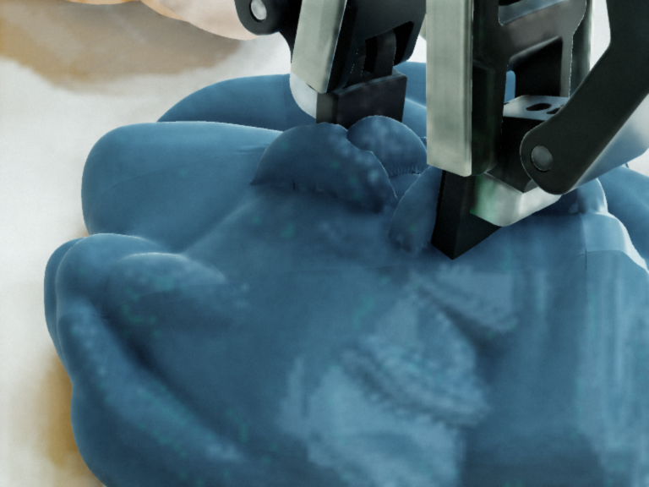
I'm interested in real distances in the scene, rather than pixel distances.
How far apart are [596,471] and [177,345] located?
9.0 cm

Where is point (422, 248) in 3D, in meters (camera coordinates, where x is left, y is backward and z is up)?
(-0.021, -0.377, -0.001)

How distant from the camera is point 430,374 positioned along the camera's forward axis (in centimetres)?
36.2

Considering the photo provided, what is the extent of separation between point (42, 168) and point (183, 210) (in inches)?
2.94

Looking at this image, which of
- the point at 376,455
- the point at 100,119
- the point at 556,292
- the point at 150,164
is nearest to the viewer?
the point at 376,455

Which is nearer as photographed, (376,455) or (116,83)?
(376,455)

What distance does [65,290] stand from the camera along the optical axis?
385 millimetres

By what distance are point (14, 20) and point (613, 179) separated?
202 mm

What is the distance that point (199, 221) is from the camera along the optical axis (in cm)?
40.4

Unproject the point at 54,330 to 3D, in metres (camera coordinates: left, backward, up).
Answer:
(0.059, -0.389, -0.019)

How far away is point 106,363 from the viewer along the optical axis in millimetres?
368

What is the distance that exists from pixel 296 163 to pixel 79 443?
0.077 meters

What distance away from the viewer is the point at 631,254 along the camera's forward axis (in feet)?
1.243

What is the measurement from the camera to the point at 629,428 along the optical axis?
358mm

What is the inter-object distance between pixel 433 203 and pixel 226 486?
0.246 ft

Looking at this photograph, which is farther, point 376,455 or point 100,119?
point 100,119

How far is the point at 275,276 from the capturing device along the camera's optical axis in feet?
1.223

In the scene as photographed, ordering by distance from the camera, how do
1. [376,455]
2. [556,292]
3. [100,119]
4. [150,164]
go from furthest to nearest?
[100,119] > [150,164] > [556,292] > [376,455]

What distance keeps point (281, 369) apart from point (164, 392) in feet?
0.085

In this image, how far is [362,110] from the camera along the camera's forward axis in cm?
39.4

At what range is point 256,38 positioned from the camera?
0.521 m

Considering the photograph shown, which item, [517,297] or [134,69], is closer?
[517,297]

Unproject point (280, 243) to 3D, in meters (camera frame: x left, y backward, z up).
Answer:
(0.009, -0.381, 0.000)
